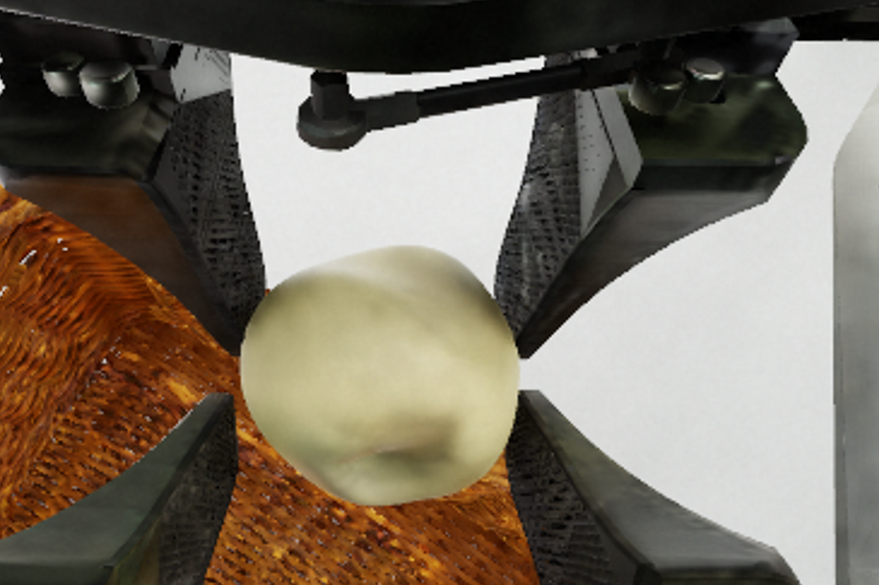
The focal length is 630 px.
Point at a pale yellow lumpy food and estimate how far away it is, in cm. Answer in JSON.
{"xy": [417, 410], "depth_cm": 11.1}
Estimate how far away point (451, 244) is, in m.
0.305
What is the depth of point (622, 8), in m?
0.064
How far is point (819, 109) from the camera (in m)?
0.309
